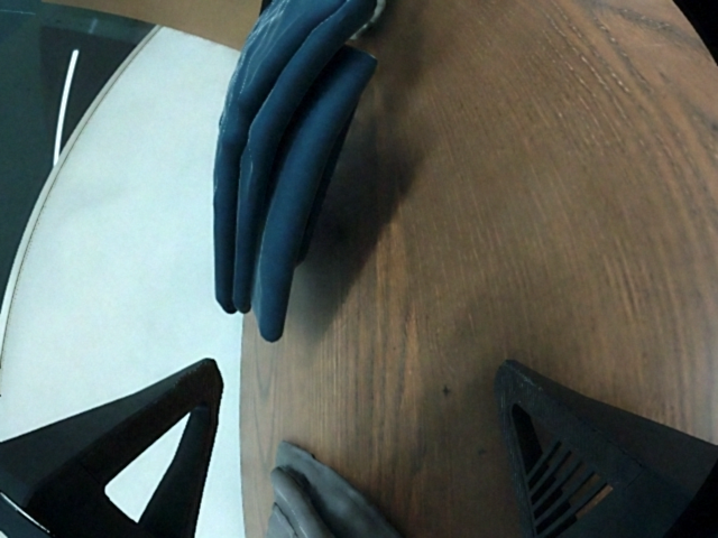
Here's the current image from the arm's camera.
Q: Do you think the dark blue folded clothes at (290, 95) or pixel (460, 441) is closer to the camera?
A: The dark blue folded clothes at (290, 95) is nearer.
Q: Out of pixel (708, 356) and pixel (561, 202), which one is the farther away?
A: That would be pixel (561, 202).
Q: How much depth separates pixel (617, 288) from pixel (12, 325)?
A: My estimate is 5.9 in.
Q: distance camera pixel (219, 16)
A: Looks like 22.4 in.
